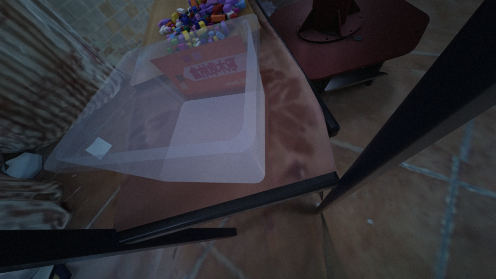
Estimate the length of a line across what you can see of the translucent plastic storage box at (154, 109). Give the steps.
Physical size: about 18.1 cm
Opposite edges: (154, 43), (154, 179)
Size in pixels = 179 - 43 = 136 px
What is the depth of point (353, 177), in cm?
13.7
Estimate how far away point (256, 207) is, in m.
0.19
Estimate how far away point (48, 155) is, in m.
1.18
